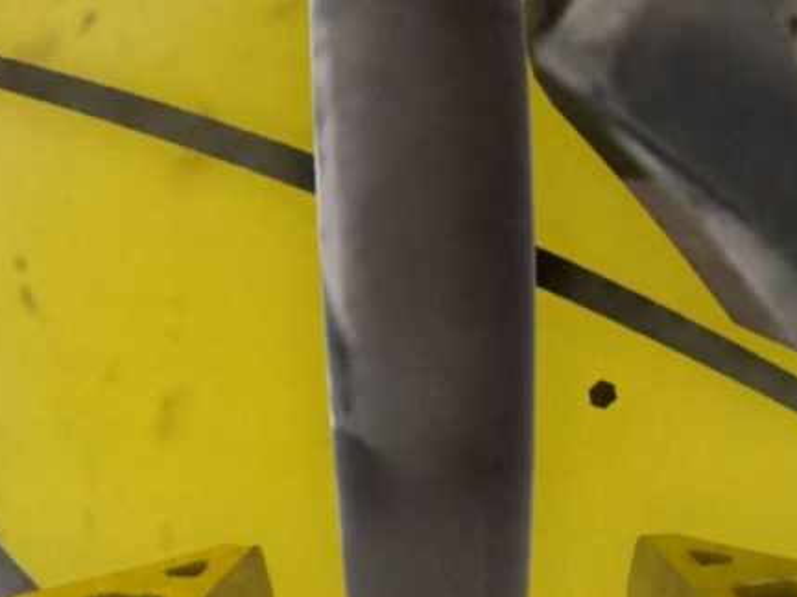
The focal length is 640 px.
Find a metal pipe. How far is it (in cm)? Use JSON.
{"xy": [419, 179], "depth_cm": 7.2}
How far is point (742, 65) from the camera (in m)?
0.08
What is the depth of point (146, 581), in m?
0.08
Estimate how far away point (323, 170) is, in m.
0.08
